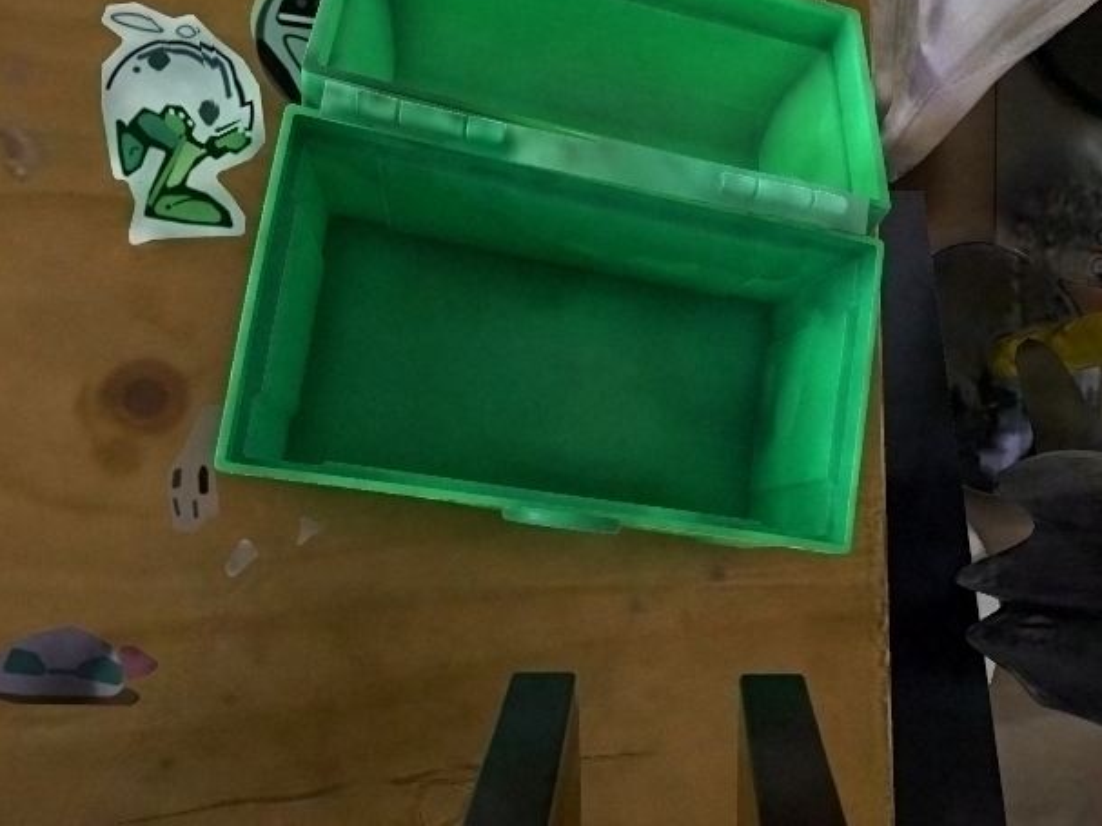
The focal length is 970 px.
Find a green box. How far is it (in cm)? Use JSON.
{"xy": [538, 247], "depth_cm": 25.9}
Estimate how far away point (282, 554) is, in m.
0.245
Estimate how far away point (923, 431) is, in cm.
90.6
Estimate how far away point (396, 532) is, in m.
0.254
